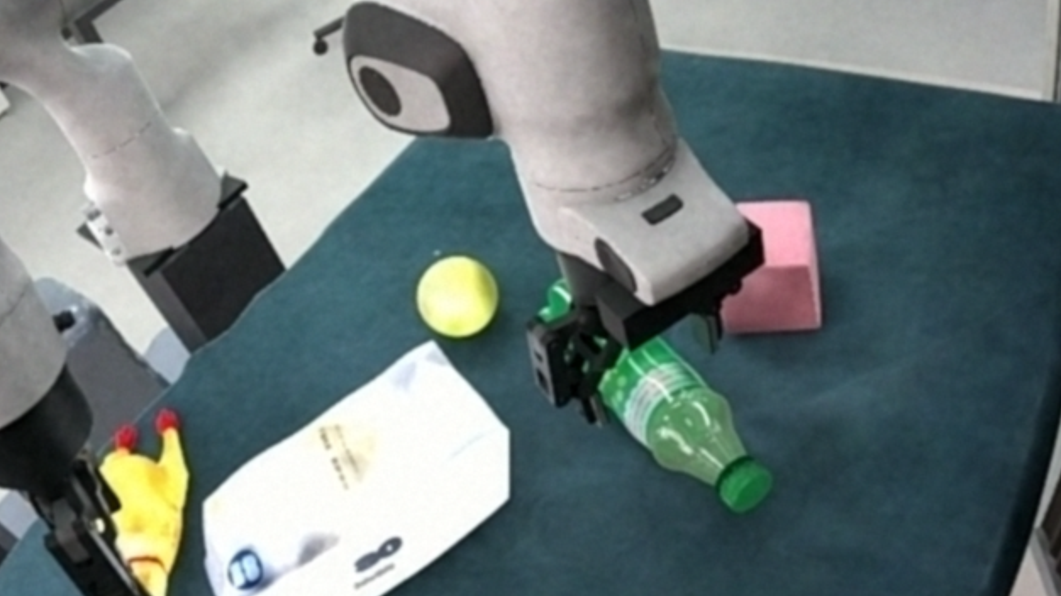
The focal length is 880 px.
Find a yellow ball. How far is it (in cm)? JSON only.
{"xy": [451, 302], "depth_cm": 70.3}
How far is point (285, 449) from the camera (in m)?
0.554
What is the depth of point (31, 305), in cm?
38.2
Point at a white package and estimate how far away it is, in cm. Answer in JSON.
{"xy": [368, 513], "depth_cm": 50.7}
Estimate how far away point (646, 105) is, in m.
0.412
